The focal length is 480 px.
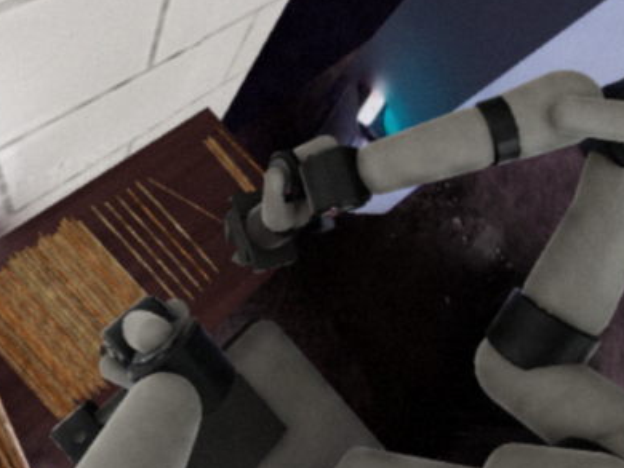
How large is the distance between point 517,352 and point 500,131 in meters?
0.21

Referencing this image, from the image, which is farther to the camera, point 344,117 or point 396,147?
point 344,117

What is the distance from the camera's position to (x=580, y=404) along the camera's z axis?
1.468 ft

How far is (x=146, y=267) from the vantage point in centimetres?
77.3

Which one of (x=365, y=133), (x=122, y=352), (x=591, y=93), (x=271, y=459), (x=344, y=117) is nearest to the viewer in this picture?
(x=122, y=352)

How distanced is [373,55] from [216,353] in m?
0.87

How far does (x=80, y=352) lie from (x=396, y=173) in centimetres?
53.3

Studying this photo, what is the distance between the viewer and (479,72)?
784 millimetres

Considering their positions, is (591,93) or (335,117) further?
(335,117)

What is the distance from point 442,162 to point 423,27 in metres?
0.56

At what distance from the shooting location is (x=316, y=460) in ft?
3.21

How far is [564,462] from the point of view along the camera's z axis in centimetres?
38.3

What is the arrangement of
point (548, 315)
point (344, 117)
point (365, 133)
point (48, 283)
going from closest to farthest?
point (548, 315) → point (48, 283) → point (365, 133) → point (344, 117)

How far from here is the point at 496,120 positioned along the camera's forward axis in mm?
442

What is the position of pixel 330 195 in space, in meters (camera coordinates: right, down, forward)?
(0.016, -0.038, 0.465)

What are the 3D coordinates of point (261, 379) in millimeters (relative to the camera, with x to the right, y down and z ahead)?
(-104, 288, 975)

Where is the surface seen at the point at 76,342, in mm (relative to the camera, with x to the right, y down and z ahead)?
(-349, 159, 699)

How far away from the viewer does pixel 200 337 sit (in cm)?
35.7

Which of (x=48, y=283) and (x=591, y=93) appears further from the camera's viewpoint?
(x=48, y=283)

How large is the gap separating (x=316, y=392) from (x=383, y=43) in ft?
2.45

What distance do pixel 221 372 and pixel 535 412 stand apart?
301 mm

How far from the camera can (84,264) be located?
2.403 ft

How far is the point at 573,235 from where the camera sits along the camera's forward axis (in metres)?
0.47
